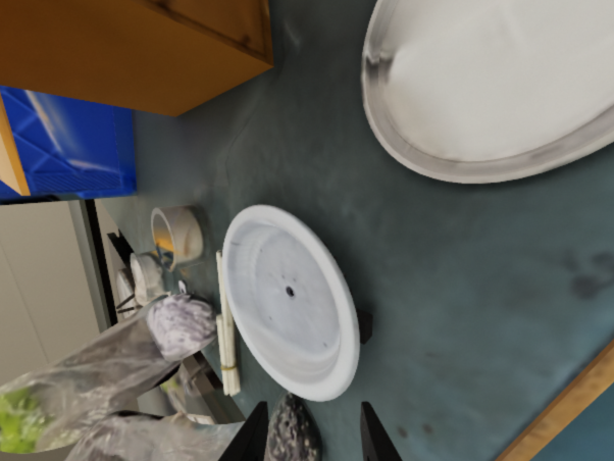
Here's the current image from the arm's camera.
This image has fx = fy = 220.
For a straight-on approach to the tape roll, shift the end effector 178 mm left and 3 mm up.
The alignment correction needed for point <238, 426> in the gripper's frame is 86 mm left and 162 mm down.
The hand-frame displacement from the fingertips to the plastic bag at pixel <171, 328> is 208 mm left, 117 mm down and 198 mm forward.
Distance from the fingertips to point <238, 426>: 212 mm.
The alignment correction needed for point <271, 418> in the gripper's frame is 51 mm left and 154 mm down.
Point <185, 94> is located 287 mm from the end effector's fingertips.
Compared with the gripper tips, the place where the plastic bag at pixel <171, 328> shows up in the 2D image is higher.
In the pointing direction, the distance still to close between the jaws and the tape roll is 198 mm.
